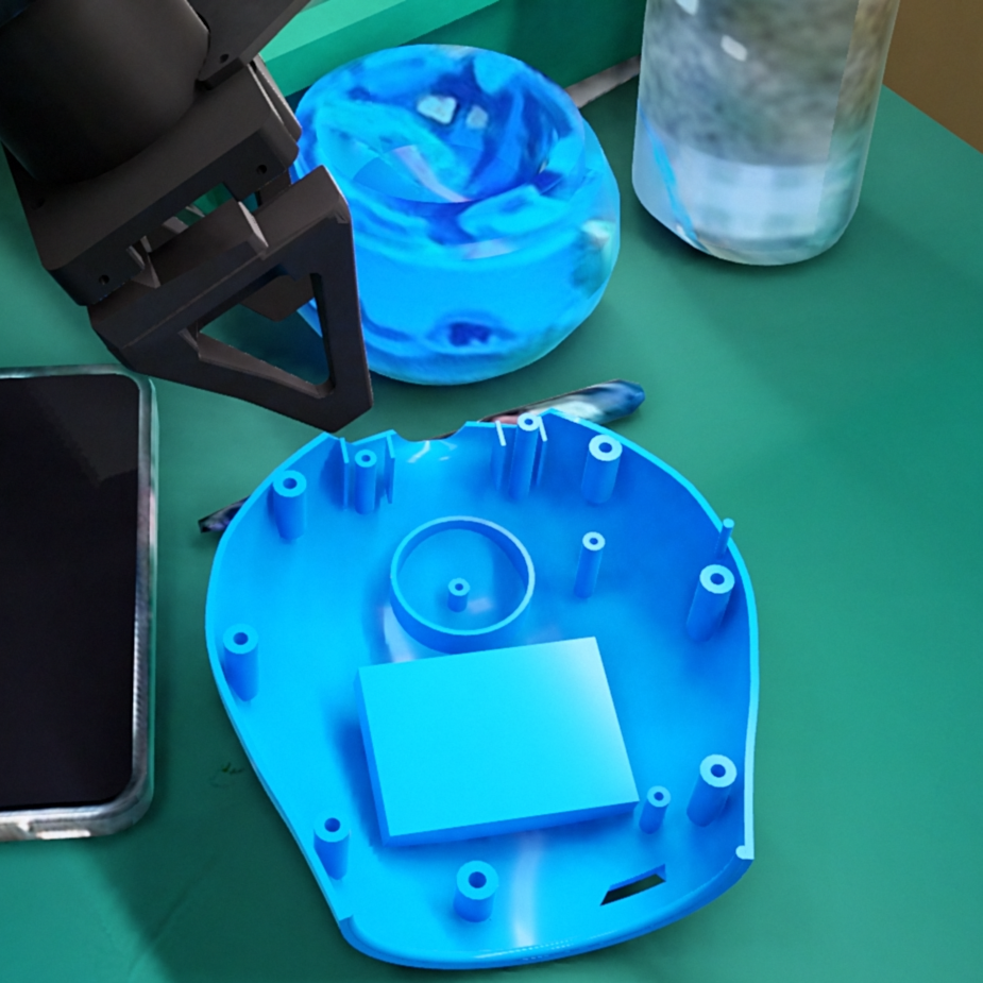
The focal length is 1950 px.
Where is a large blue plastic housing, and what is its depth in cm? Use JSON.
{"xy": [424, 616], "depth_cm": 52.9}
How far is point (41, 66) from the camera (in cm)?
44.5
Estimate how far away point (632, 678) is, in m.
0.51
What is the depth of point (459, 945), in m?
0.46
